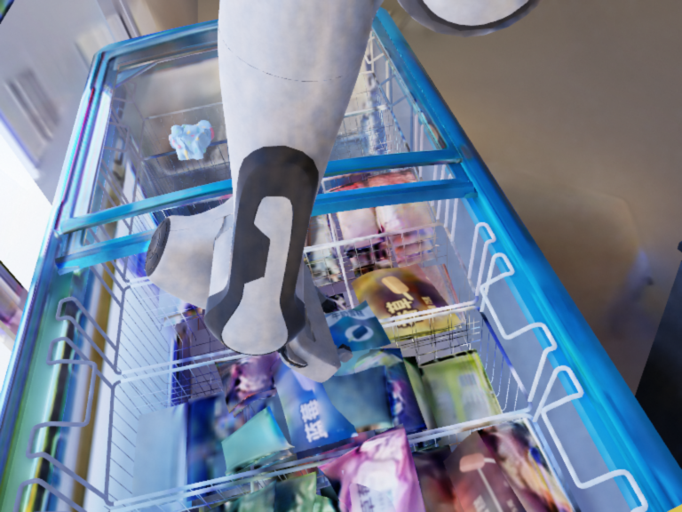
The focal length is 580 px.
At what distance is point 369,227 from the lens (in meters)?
1.023

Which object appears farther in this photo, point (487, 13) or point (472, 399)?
point (472, 399)

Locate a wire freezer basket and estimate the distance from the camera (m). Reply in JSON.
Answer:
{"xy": [476, 297], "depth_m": 0.858}

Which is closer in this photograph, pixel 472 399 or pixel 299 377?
pixel 299 377

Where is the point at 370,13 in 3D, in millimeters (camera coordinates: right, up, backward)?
(20, 165, -393)

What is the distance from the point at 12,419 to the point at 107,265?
33.3 centimetres

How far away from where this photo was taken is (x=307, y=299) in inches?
30.36

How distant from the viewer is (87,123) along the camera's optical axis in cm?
105.4

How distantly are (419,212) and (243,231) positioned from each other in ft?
1.939

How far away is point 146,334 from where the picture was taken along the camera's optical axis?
3.330 ft

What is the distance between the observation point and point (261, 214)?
45.3cm

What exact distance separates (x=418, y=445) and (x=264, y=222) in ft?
1.458

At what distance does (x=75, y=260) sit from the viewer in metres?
0.796

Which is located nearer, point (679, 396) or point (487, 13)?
point (487, 13)

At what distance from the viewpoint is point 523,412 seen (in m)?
0.719

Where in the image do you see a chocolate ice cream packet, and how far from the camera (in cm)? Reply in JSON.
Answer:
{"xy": [483, 484], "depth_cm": 65.4}

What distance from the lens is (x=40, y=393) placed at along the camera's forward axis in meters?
0.675

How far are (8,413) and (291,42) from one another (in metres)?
0.527

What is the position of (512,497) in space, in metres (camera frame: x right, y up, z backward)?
(0.191, -0.268, -0.639)
